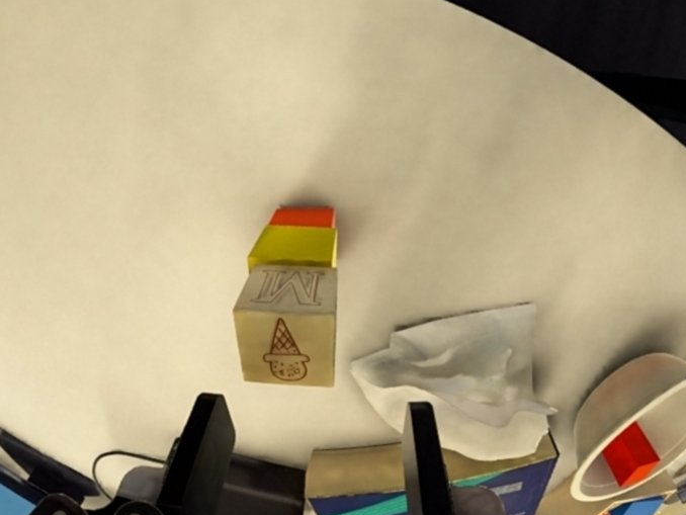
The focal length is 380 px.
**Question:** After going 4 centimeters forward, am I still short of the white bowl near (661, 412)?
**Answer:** Yes

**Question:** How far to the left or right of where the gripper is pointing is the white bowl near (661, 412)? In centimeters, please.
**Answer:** 29.3 right

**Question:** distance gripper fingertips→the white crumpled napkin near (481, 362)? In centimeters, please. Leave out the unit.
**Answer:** 15.7

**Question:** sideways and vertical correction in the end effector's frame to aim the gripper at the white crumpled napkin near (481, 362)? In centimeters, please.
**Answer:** 9.1 right, 7.7 down

